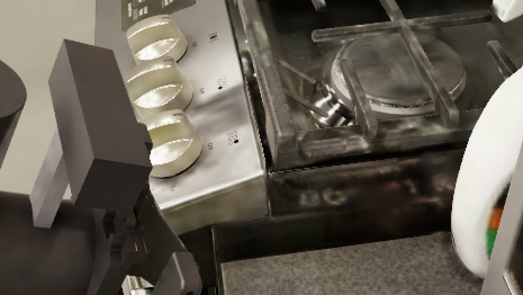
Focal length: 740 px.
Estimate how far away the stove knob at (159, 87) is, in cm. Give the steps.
True size ≈ 4.8 cm
Opposite edges: (131, 98), (186, 77)
Apparent size = √((186 − 131)² + (98 − 77)²) = 59 px
Depth = focal length × true size ÷ apparent size = 740 × 4.8 ÷ 59 = 60.2 cm
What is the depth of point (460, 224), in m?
0.51
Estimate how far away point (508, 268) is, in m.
0.43
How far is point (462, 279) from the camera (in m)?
0.54
